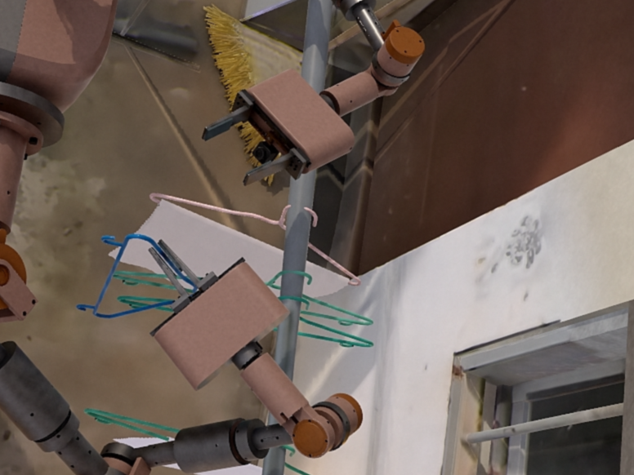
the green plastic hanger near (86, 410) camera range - 168 cm
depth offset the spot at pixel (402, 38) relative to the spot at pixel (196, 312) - 21 cm
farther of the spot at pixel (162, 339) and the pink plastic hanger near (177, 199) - the pink plastic hanger near (177, 199)
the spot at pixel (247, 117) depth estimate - 153 cm
